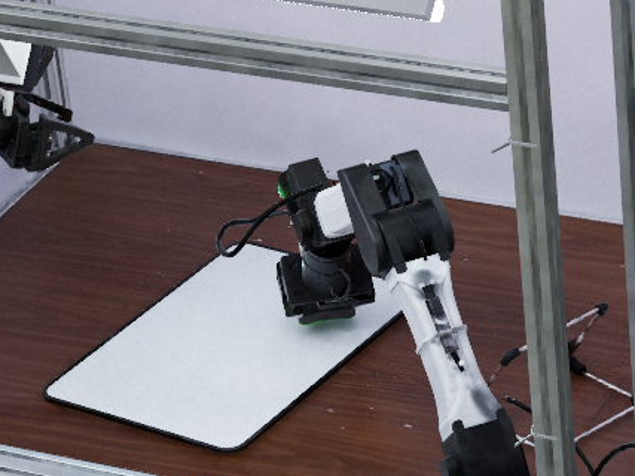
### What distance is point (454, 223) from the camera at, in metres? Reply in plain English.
From the viewpoint of this photo, point (454, 223) is 4.48 m away.

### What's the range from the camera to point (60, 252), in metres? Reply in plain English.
The distance between the lens and point (60, 252) is 4.52 m.

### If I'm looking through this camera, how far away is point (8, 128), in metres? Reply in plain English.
From where the picture was taken, point (8, 128) is about 4.10 m away.

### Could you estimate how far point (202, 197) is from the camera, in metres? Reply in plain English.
From the lens, point (202, 197) is about 4.61 m away.

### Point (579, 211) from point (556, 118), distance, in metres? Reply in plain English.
Measured point to point, point (579, 211) and point (556, 118) are 0.13 m apart.

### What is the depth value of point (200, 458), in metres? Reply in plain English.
Looking through the camera, point (200, 458) is about 4.05 m away.

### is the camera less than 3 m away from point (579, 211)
No

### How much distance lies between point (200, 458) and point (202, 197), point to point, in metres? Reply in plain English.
As the crow flies, point (200, 458) to point (202, 197) is 0.64 m.

